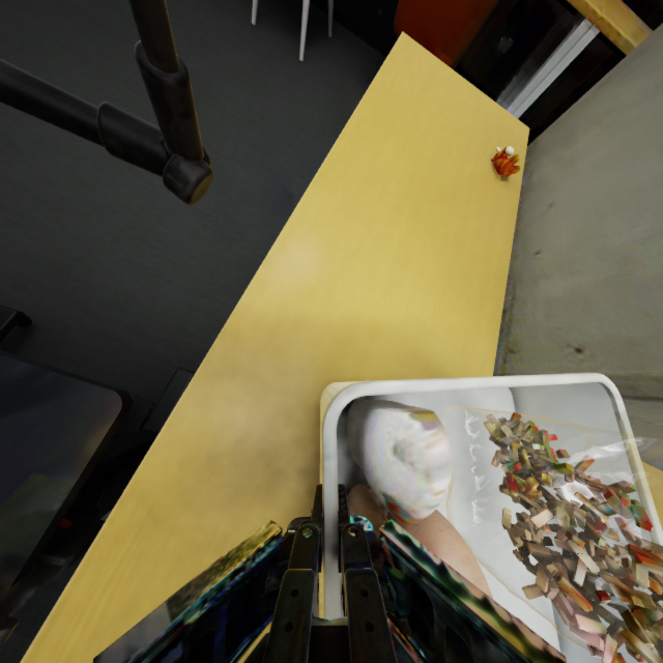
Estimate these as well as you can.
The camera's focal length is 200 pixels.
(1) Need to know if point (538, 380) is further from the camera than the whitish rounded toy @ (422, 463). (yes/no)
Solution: Yes
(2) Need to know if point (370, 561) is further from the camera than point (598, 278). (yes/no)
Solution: No
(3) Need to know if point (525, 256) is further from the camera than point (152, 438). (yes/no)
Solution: No
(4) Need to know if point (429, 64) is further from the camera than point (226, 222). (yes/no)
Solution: No
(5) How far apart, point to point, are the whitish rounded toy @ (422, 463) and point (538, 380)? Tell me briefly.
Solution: 139 millimetres or so.
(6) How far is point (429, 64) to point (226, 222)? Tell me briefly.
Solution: It comes to 995 millimetres.
